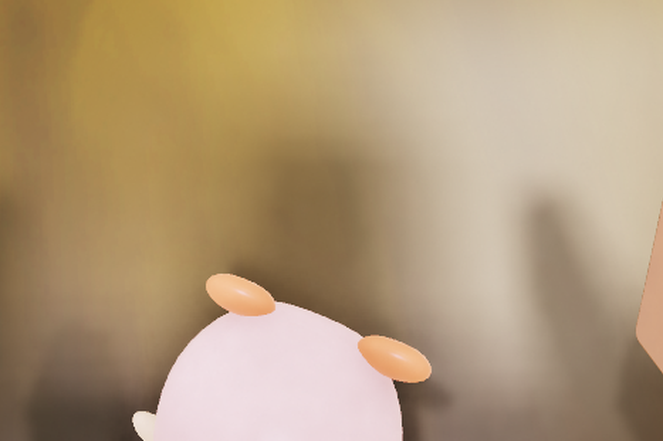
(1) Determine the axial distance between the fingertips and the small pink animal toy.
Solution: 0.8 cm along the approach axis.
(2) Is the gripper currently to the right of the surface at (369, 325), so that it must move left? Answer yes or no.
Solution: No
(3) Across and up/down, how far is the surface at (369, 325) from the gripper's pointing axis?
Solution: Move 1.8 cm right and 3.0 cm down.
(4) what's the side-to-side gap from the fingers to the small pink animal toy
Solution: 0.5 cm right or so.
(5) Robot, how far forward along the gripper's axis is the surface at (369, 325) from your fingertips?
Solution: Approximately 3.5 cm.
